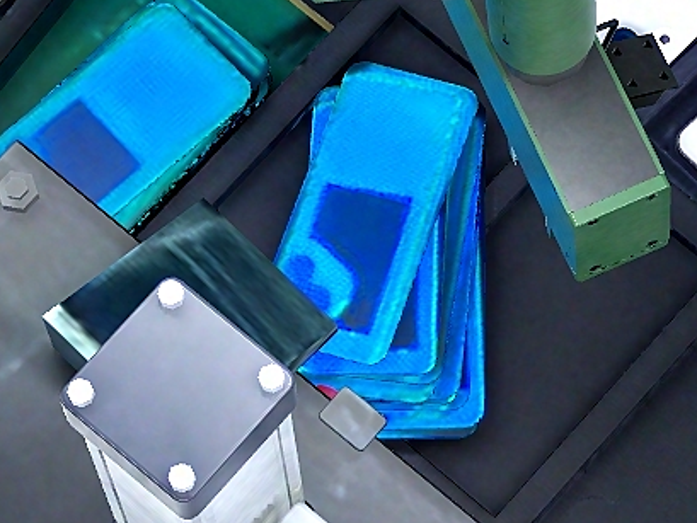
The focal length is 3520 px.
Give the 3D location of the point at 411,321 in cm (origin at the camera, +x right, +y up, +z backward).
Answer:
(3.2, -3.0, -177.3)

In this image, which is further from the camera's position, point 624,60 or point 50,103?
point 50,103

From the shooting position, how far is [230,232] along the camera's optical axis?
4.765 feet

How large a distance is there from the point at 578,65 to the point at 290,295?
15.1 centimetres

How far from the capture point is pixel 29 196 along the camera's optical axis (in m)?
1.464

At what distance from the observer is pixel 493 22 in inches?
54.48

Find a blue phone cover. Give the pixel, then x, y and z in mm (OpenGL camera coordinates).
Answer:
(372,183), at (12, 40, -1803)

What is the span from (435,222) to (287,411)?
0.565 metres

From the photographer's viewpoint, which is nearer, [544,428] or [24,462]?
[24,462]

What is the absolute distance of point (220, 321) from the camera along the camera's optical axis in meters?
1.224

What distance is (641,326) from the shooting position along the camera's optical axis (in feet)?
5.902

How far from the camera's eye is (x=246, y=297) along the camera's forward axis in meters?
1.437

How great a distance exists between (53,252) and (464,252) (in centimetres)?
37.5

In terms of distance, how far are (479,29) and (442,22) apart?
0.408 m

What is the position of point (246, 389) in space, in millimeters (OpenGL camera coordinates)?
(-35, -44, -1216)

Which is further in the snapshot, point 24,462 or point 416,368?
point 416,368

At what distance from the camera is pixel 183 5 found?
1855 mm

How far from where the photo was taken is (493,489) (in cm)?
177.4
